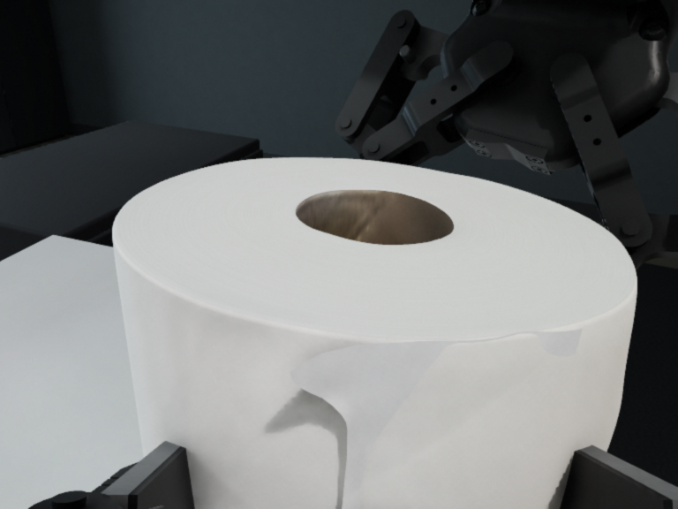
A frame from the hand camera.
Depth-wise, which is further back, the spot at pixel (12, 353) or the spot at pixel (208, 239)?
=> the spot at pixel (12, 353)
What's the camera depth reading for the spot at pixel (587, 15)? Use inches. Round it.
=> 7 in
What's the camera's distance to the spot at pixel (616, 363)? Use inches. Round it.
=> 4 in
